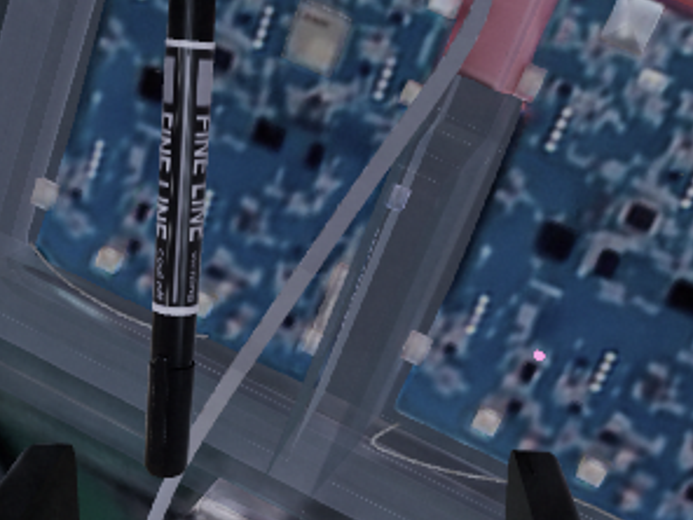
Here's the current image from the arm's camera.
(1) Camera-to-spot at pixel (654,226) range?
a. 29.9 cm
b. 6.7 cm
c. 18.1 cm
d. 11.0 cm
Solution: a
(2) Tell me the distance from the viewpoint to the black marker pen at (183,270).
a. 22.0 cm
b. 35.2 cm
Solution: a
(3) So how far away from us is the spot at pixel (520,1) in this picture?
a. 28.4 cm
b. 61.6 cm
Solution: a
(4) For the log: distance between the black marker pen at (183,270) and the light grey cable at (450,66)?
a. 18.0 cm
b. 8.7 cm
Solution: b
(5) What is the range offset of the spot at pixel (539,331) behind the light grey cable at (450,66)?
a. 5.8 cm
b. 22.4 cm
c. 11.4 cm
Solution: a
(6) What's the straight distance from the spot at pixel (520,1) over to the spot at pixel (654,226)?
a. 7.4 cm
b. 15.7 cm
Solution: a
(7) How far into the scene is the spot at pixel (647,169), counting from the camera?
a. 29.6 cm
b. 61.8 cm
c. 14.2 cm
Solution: a
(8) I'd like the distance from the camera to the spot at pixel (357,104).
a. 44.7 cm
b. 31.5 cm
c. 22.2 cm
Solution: b
